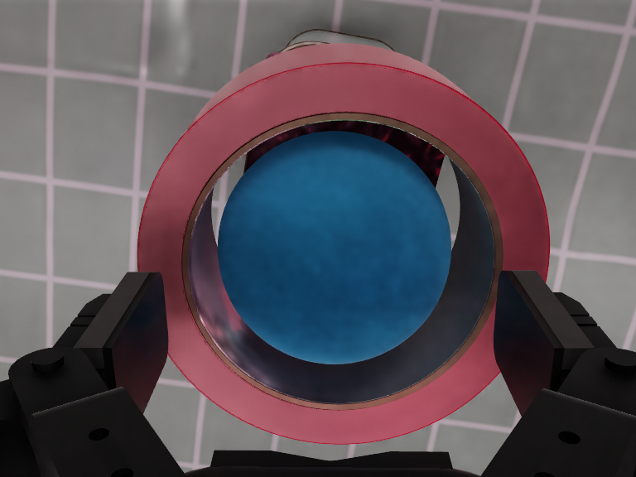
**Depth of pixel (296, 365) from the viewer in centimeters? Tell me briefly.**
About 19.6 cm.

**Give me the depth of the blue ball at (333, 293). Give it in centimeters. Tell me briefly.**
Around 15.3 cm.

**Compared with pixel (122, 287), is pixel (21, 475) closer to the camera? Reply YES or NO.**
YES

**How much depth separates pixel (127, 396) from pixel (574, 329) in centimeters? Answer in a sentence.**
Pixel (574, 329) sits 3.0 cm further back.

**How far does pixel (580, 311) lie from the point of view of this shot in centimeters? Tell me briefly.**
Roughly 13.7 cm.

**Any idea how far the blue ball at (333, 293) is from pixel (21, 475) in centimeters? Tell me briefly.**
Close to 7.3 cm.

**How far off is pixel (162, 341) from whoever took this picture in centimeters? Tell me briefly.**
Estimated at 15.2 cm.

